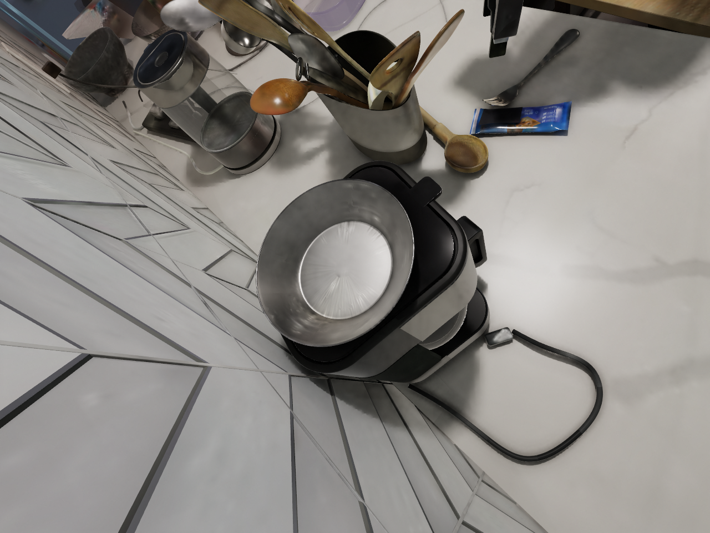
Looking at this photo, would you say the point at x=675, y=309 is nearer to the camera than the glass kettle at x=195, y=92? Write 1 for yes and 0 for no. 1
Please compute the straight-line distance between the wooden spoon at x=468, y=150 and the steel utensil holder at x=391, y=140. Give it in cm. 12.6 cm
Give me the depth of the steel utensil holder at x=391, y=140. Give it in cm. 54.1 cm
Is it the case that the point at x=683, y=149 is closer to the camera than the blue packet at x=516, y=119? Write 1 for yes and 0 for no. 1
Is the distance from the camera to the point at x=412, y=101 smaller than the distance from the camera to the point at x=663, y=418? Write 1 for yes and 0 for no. 0
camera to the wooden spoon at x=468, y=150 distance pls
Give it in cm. 55.9 cm
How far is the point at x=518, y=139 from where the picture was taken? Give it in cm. 53.8 cm
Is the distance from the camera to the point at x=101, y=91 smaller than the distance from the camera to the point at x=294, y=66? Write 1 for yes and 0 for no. 0
